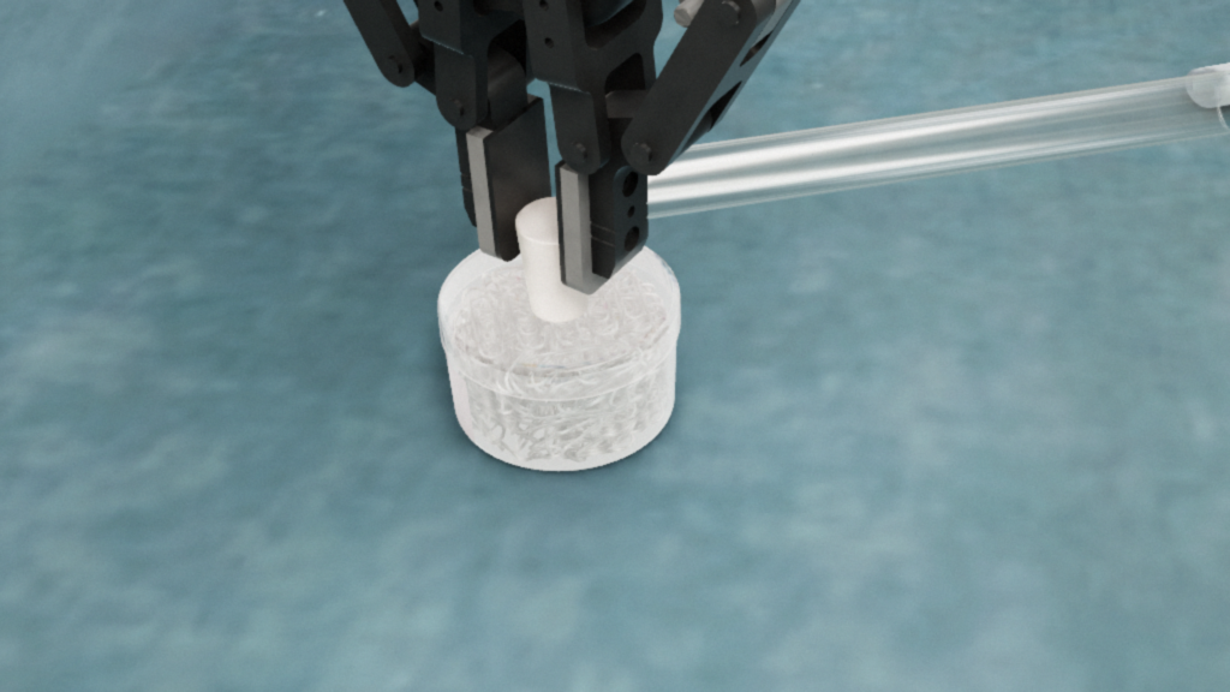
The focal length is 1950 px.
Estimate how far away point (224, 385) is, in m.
0.532
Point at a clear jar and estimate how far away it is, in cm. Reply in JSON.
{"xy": [523, 424], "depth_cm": 48.8}
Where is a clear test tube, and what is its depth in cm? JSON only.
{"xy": [1165, 103], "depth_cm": 59.2}
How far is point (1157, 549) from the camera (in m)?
0.471
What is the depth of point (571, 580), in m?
0.469
